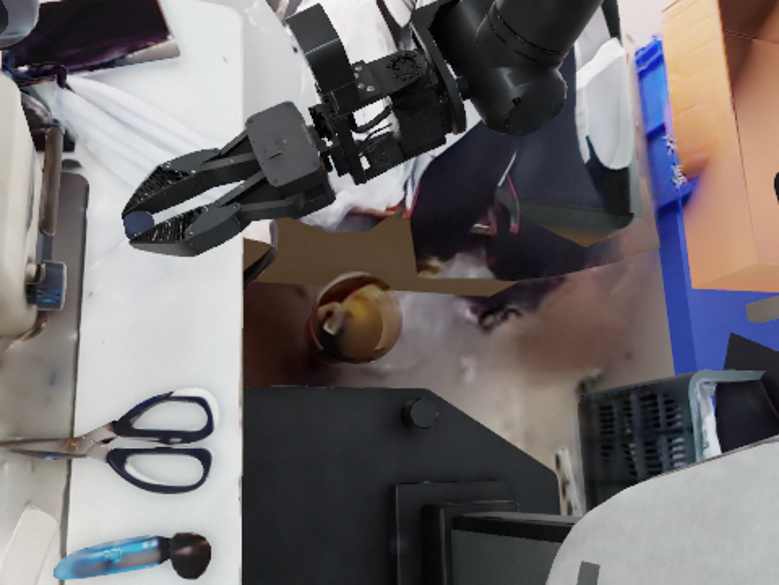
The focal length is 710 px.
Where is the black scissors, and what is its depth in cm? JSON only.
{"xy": [93, 441], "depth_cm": 59.3}
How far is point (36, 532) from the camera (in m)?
0.467
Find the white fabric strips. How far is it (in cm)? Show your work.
Position in the image: (80, 112)
Edges: (94, 155), (116, 120)
Size in pixels = √((116 − 94)² + (155 − 120)²) = 41 px
True size ≈ 3.9 cm
Depth = focal length × true size / size in pixels = 710 × 3.9 / 41 = 67.5 cm
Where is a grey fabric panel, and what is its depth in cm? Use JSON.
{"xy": [598, 147], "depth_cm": 124.3}
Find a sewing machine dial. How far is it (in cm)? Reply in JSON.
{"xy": [47, 296], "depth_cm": 54.9}
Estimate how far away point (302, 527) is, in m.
1.139
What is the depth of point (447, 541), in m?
1.114
